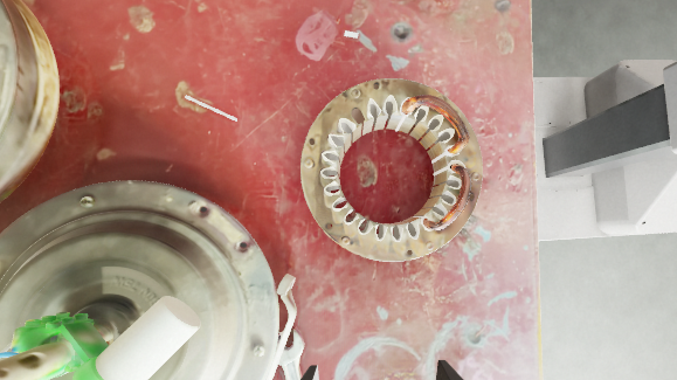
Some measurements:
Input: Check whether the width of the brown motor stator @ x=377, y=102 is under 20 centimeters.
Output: yes
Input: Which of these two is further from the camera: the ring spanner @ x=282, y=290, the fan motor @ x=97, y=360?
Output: ring spanner
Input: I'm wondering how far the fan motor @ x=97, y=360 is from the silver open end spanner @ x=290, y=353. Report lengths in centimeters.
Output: 13.4
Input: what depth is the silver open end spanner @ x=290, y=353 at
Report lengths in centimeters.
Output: 25.4
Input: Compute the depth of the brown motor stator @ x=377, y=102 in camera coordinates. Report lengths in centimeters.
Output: 23.1
